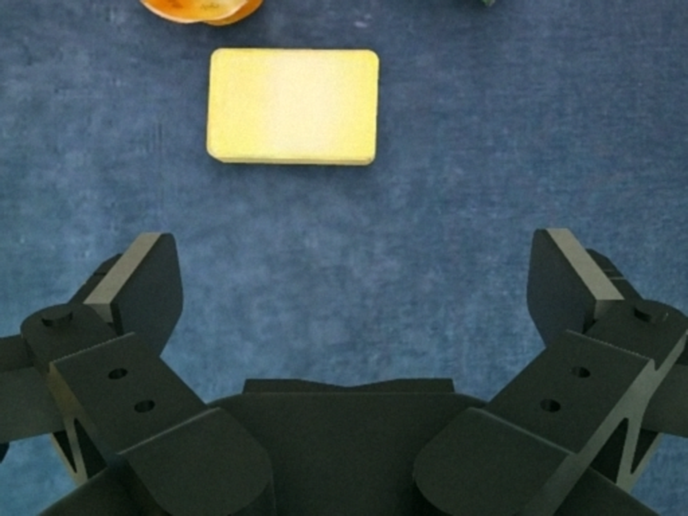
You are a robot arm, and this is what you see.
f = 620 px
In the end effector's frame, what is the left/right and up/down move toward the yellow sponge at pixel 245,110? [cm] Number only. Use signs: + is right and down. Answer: -7.4, 1.9
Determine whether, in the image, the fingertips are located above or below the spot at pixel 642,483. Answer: above
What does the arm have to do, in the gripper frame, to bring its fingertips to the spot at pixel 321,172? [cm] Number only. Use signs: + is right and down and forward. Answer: -2.4, 6.4, 27.9
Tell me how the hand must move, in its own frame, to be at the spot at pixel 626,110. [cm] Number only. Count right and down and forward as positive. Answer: 18.7, 2.3, 29.4
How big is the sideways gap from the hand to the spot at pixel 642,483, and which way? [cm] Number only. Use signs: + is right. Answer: 19.7
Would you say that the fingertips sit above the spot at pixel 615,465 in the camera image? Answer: yes
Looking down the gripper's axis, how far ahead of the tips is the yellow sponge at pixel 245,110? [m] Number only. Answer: 0.269
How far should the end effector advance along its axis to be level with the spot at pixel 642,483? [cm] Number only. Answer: 18.1
